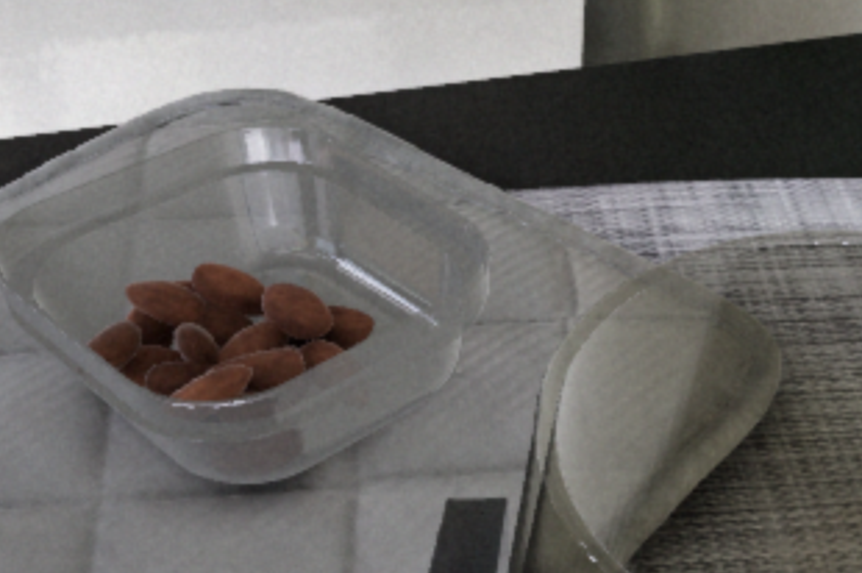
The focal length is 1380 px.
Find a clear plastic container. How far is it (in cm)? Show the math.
Location: (385, 271)
Edges: (80, 380), (439, 201)
Apparent size = sqrt((439 - 80)^2 + (380 - 201)^2) = 401 px
Physical size: about 8.8 cm
Distance from the camera = focal length * physical size / apparent size = 1380 * 8.8 / 401 = 30.3 cm
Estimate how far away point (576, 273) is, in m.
0.353
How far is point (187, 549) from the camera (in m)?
0.277
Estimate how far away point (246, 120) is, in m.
0.400
